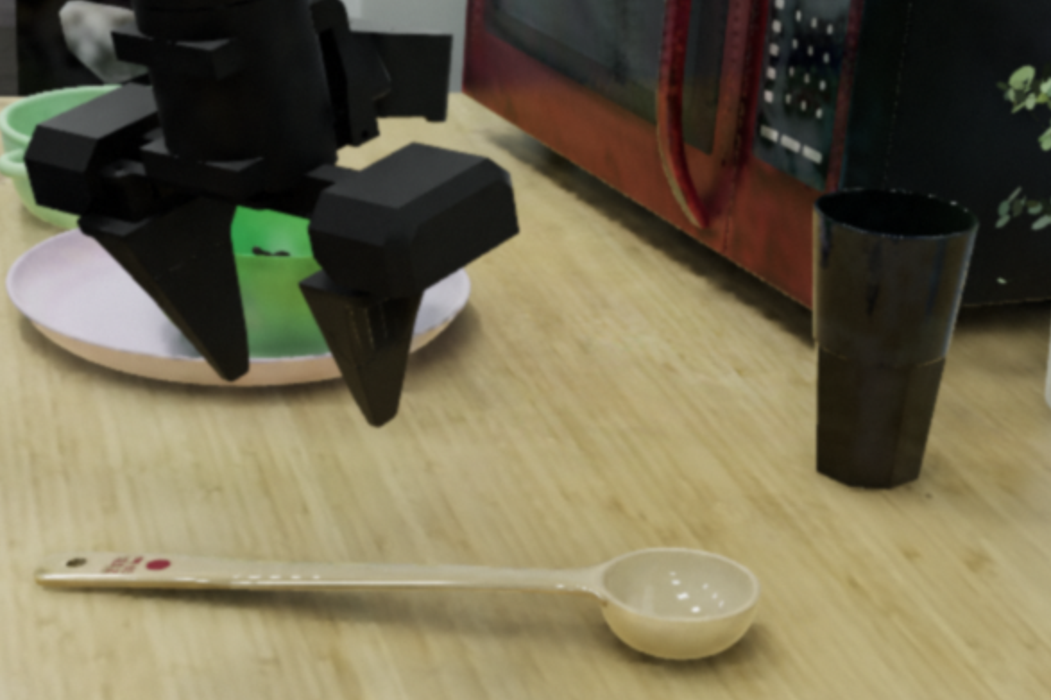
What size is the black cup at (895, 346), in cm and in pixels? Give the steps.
Actual size ≈ 14.4 cm
Edges: (895, 189), (895, 488)
Size in pixels = 488 - 189 = 299 px
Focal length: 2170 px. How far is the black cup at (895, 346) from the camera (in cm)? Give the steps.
Distance = focal length × actual size / size in pixels = 2170 × 14.4 / 299 = 104.5 cm
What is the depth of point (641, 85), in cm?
131.7
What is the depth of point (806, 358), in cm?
119.5
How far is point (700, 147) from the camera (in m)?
1.265
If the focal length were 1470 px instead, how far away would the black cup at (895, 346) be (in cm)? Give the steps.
Distance = focal length × actual size / size in pixels = 1470 × 14.4 / 299 = 70.8 cm
